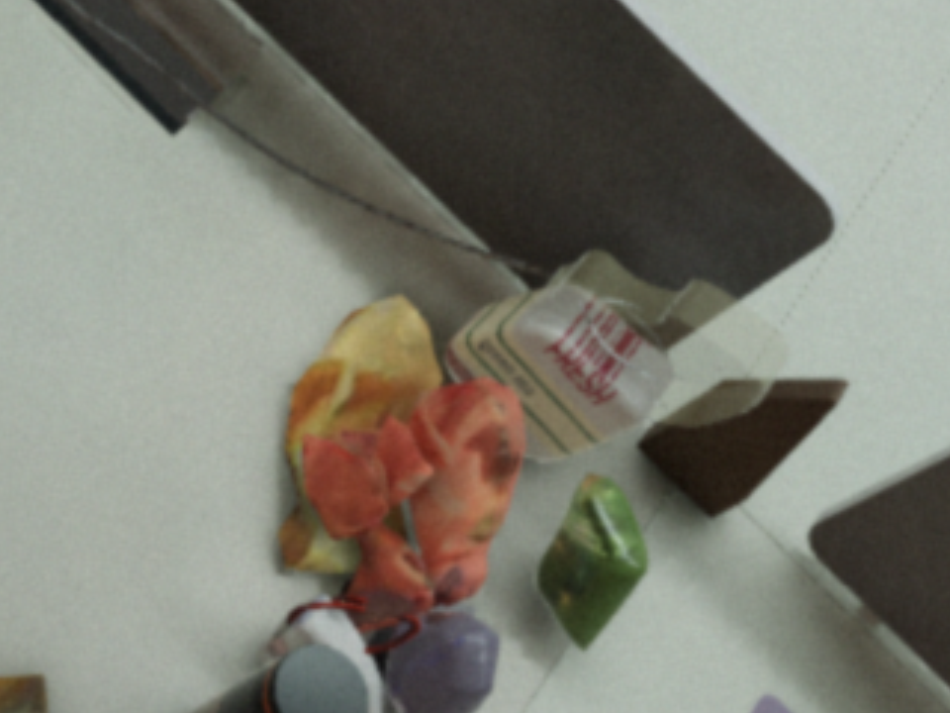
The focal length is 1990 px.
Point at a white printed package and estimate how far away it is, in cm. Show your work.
Pixel: (583, 357)
Endpoints: (591, 249), (634, 427)
Apparent size = √((634 - 591)² + (427 - 249)²) = 183 px
Physical size ≈ 14.1 cm
Distance from the camera = focal length × physical size / apparent size = 1990 × 14.1 / 183 = 153.3 cm
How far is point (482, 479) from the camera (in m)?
1.472
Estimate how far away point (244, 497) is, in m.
1.514
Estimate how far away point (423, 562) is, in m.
1.500
